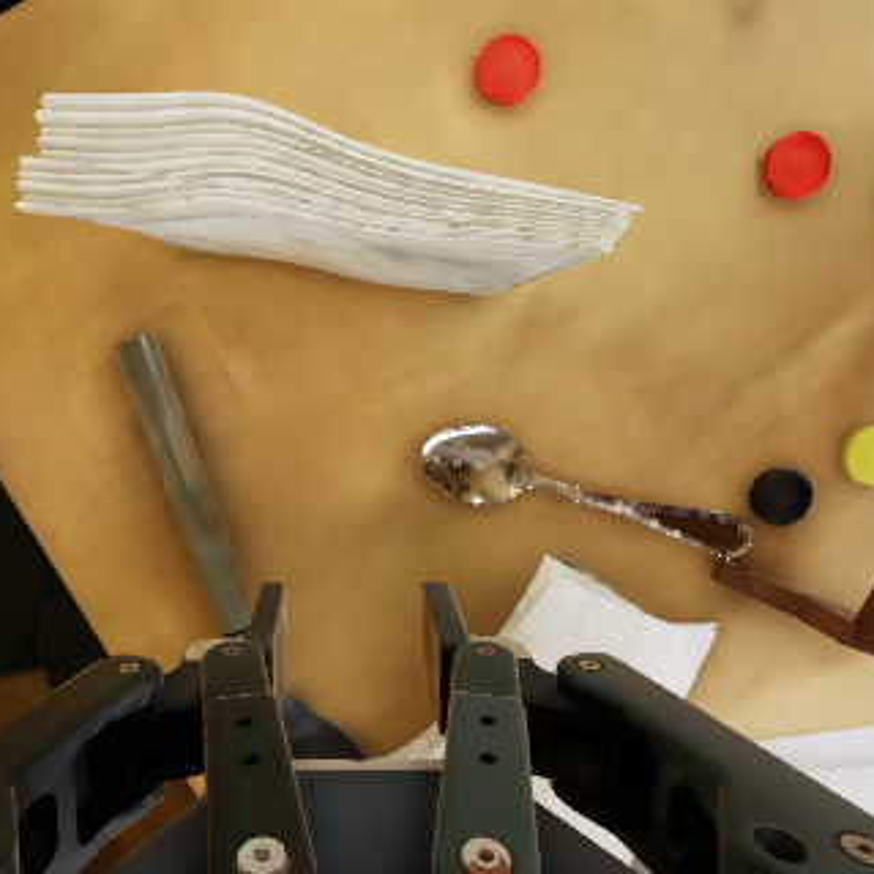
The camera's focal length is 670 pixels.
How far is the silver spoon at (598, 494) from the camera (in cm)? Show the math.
Actual size ≈ 18.7 cm
Opposite edges: (423, 450), (753, 533)
Size in the image = sqrt((753 - 423)^2 + (533 - 450)^2) = 340 px
Distance = focal length * actual size / size in the image = 670 * 18.7 / 340 = 36.9 cm
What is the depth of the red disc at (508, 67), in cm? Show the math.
Actual size ≈ 3.4 cm
Opposite edges: (508, 32), (508, 106)
Size in the image = 106 - 32 = 74 px
Distance = focal length * actual size / size in the image = 670 * 3.4 / 74 = 30.8 cm
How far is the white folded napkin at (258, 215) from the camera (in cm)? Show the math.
Actual size ≈ 15.6 cm
Opposite edges: (16, 183), (572, 257)
Size in the image = sqrt((572 - 16)^2 + (257 - 183)^2) = 561 px
Distance = focal length * actual size / size in the image = 670 * 15.6 / 561 = 18.6 cm
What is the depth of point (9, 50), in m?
0.33
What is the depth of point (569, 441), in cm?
36.0
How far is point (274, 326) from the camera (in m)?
0.35
